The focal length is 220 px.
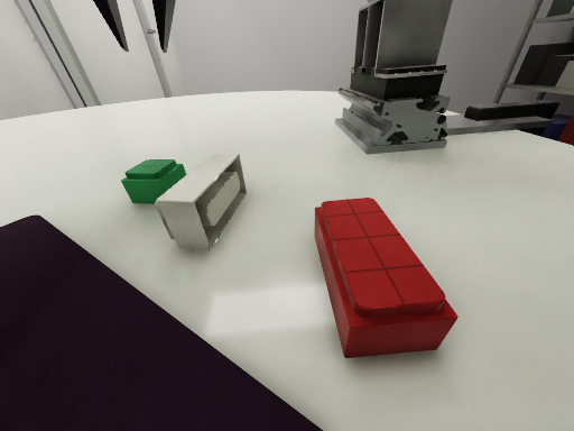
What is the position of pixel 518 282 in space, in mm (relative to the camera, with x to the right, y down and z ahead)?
(97, 28, 94)

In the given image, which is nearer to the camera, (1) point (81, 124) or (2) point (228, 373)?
(2) point (228, 373)

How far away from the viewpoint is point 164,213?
0.110m

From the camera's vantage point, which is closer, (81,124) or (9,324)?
(9,324)

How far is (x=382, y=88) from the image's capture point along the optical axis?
0.205 metres

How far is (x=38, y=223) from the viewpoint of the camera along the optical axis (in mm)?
150

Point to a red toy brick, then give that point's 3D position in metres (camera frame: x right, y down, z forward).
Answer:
(392,318), at (0.031, 0.030, 0.064)

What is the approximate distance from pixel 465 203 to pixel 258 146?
0.208m

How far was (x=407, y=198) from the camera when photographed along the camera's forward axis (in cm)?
15.2

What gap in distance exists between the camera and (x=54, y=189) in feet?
0.666

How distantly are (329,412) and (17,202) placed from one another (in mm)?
274

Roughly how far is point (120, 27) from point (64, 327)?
0.653 ft

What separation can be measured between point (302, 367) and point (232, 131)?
323mm

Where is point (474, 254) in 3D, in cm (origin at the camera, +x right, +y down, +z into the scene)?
(9.1, 1.9, 10.8)

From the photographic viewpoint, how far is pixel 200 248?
0.396 feet

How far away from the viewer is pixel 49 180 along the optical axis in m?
0.221

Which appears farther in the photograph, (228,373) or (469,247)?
(469,247)

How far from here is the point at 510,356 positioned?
0.072 metres

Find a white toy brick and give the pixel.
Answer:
(223,184)
